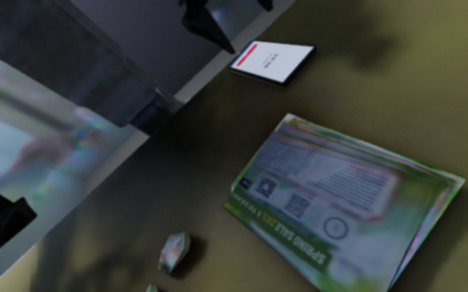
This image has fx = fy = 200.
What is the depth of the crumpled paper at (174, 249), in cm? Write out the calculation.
Real size ~ 5.6 cm
Edges: (159, 269), (188, 231)
Size in the image = sqrt((188 - 159)**2 + (269 - 231)**2) = 48 px
Distance from the camera = focal length * real size / size in the image = 200 * 5.6 / 48 = 23.3 cm
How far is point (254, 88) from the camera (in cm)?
33.0
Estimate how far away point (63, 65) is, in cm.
50.8
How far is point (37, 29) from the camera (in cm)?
45.5
